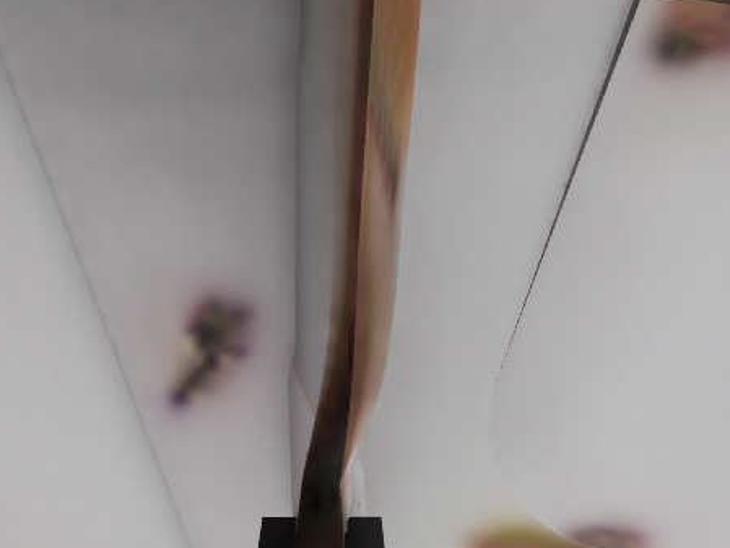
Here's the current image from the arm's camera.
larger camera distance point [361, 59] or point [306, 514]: point [306, 514]
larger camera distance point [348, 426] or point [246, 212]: point [246, 212]
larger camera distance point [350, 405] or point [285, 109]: point [285, 109]
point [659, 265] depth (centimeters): 28.0
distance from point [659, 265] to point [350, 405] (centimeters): 12.9
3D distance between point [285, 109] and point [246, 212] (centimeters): 3.2
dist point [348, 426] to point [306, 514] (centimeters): 1.8
